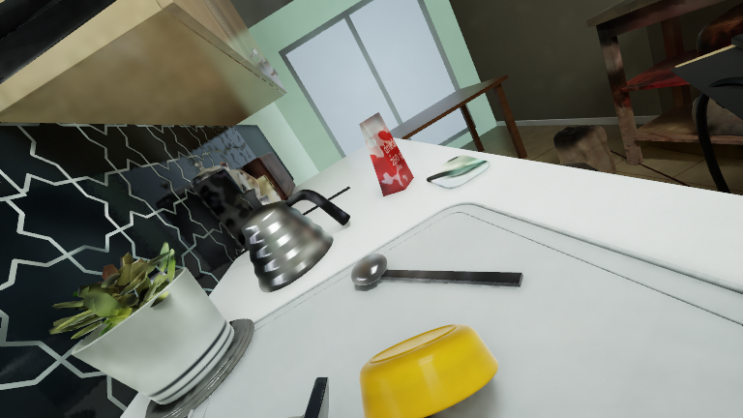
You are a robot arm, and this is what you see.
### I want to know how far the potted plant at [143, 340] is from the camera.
Approx. 0.279 m.

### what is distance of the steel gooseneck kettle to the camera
Approx. 0.456 m.

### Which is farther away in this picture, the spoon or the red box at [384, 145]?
The red box.

